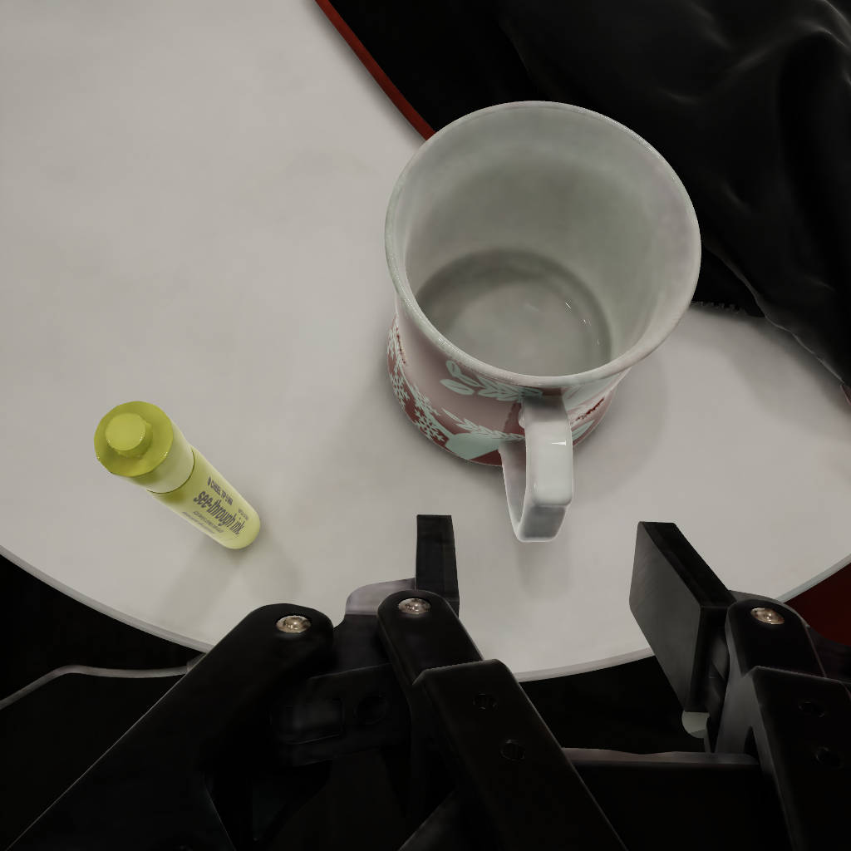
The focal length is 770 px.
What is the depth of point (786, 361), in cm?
31.3
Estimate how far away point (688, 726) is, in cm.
91.6
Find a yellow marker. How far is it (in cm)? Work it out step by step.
Pixel: (211, 494)
Edges: (190, 523), (229, 482)
Apparent span = sqrt((229 - 190)^2 + (523 - 482)^2) = 57 px
Real span: about 1.7 cm
Distance from the camera = focal length * real span / apparent span = 770 * 1.7 / 57 = 23.0 cm
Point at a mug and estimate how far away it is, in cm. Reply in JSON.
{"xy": [574, 290], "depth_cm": 30.9}
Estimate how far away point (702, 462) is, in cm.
29.9
